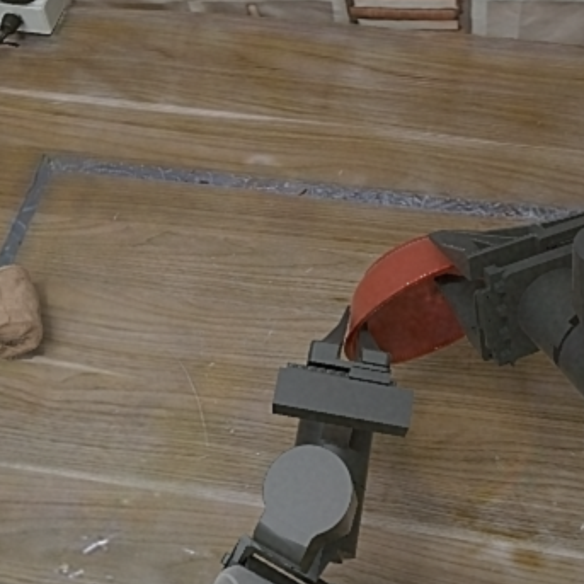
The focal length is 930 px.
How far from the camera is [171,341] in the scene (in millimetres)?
942

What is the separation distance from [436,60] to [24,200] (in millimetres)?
516

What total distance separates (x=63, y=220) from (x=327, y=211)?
29.0 centimetres

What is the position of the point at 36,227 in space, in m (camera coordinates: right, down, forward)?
(-0.279, -0.072, 1.025)

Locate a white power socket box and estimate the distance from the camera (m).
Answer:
[24, 0], 1.135 m

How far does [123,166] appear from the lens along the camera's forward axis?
106.3 cm

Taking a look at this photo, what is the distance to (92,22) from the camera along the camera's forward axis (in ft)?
3.905

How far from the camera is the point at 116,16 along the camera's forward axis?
119.5cm

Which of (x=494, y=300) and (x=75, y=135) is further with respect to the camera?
(x=75, y=135)

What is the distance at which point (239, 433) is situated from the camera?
88.7 centimetres

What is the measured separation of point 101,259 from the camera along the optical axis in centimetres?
99.8

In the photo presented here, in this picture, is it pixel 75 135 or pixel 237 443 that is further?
pixel 75 135

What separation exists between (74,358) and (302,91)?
1.377 ft

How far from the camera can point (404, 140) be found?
1061 millimetres

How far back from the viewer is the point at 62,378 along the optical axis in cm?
92.7

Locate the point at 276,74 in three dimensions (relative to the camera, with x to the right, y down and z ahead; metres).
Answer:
(-0.019, -0.267, 1.126)

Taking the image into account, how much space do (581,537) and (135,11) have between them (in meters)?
0.830

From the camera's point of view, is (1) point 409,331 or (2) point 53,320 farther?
(2) point 53,320
